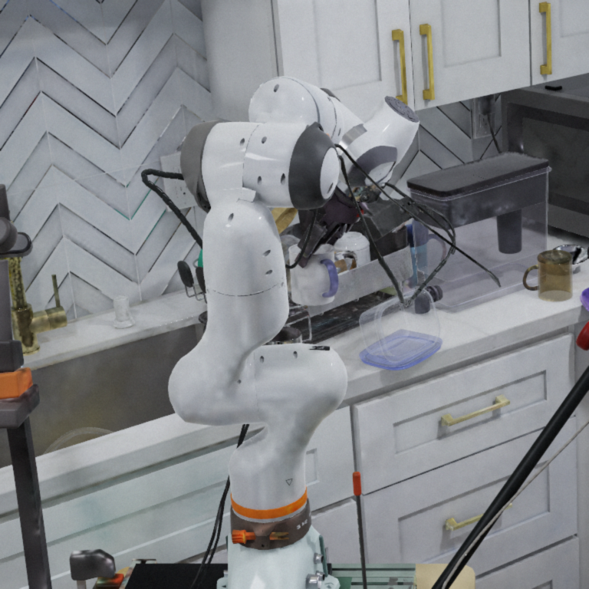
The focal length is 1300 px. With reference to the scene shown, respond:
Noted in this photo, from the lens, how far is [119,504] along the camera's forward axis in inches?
85.04

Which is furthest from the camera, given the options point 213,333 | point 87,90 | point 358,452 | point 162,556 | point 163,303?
point 163,303

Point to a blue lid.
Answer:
(406,363)

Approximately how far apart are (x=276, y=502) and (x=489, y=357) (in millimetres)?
796

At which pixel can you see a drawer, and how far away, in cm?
[444, 409], 247.7 cm

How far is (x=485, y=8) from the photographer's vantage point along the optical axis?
8.736 ft

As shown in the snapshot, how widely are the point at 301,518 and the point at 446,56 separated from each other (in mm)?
1144

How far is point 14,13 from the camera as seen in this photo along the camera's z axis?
2493 millimetres

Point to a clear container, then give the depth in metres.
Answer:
(381, 327), 2.329 metres

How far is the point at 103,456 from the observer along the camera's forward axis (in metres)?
2.121

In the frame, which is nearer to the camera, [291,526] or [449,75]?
[291,526]

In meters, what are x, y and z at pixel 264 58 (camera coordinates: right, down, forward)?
(-0.057, -0.454, 2.501)

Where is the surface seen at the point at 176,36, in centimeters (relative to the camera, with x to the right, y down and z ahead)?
(-24.2, -53.1, 267.6)

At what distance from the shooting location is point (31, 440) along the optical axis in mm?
1684

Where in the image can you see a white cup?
(320, 274)

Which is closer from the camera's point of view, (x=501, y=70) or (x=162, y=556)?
(x=162, y=556)

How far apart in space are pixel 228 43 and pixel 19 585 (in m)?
1.147

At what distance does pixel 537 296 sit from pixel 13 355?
130.9cm

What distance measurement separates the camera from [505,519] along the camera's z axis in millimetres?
2642

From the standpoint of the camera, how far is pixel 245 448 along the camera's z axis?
1.889 metres

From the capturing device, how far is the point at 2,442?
2.548 metres
